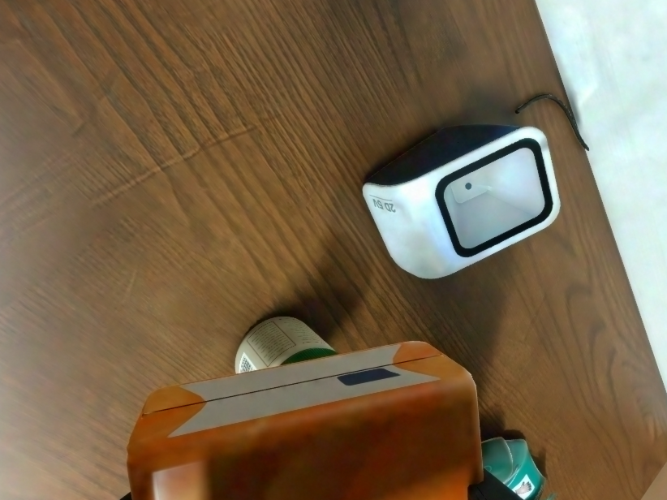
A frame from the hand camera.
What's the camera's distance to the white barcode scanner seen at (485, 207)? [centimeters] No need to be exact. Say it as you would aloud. thirty-eight centimetres
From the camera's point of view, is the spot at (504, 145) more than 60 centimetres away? no
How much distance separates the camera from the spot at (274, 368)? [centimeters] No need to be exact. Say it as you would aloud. nine centimetres
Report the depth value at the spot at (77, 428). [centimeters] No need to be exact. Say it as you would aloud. thirty-two centimetres
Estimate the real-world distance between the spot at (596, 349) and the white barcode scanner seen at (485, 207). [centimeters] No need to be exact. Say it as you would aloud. thirty-eight centimetres
